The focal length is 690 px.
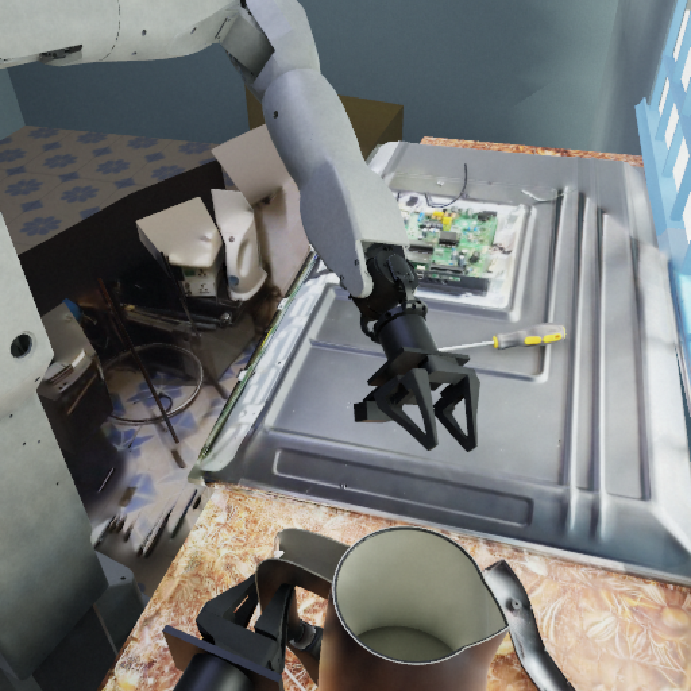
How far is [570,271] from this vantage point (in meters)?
1.168

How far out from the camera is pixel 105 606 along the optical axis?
132.7cm

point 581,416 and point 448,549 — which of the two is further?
point 581,416

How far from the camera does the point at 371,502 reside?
857mm

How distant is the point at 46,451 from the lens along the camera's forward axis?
2.696ft

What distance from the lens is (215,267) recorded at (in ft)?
7.628

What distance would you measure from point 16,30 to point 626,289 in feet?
3.054

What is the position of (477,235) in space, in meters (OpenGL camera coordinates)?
(0.238, 0.199, -1.241)

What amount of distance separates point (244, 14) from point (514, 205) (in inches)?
26.08

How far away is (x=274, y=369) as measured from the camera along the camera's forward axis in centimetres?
99.6

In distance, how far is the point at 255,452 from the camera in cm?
89.9

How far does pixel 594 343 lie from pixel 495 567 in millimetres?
445

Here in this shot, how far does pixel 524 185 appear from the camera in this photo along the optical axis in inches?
56.02

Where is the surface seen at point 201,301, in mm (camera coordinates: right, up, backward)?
(-516, 158, -2464)

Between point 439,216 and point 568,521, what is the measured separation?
0.646 meters

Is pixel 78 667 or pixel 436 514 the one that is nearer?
pixel 436 514

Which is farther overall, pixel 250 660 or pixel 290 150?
pixel 290 150
